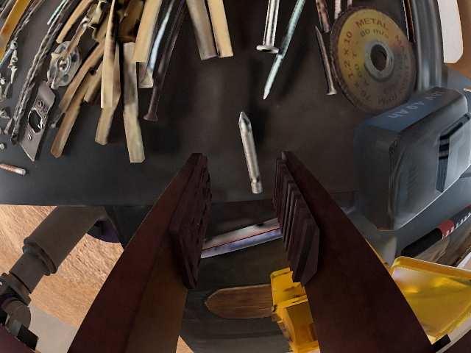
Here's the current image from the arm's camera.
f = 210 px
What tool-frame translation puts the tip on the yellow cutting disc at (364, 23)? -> right 75 millimetres / up 83 millimetres / forward 43 millimetres
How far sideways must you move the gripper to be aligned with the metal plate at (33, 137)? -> left 166 millimetres
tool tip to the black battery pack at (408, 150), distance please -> 94 millimetres
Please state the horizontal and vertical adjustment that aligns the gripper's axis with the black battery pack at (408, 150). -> right 93 millimetres / up 12 millimetres
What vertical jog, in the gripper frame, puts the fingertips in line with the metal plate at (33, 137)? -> up 18 millimetres
